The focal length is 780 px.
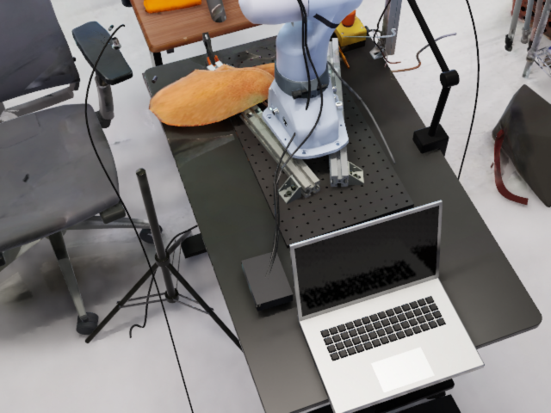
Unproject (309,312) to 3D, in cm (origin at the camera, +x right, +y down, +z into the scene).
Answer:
(6.8, 21.3, 155.7)

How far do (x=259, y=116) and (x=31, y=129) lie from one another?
75.3cm

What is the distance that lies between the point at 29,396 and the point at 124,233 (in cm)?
61.5

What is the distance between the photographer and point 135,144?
2.859 metres

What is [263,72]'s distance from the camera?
1851mm

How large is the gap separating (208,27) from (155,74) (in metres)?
0.215

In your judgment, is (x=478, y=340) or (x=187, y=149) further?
(x=187, y=149)

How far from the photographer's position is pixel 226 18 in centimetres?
211.9

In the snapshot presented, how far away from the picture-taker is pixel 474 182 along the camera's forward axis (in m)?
2.709

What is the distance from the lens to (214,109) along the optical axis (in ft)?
6.040

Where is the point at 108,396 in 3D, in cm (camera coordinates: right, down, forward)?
(-48.5, 55.3, 226.4)

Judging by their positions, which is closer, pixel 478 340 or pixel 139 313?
pixel 478 340

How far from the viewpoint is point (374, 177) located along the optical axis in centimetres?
177.8

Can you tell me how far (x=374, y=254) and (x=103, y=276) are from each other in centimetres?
125.8

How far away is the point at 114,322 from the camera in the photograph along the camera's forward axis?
2412mm

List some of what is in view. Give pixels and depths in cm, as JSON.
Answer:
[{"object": "dark grey cylinder", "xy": [215, 9], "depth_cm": 209.3}, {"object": "laptop", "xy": [387, 275], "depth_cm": 156.3}, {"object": "clamp", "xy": [209, 52], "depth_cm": 199.2}, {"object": "orange sheet", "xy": [204, 99], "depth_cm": 184.7}, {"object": "dark grey bag", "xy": [511, 133], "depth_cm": 264.8}]

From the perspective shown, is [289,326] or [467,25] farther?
[467,25]

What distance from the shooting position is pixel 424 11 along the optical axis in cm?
327.5
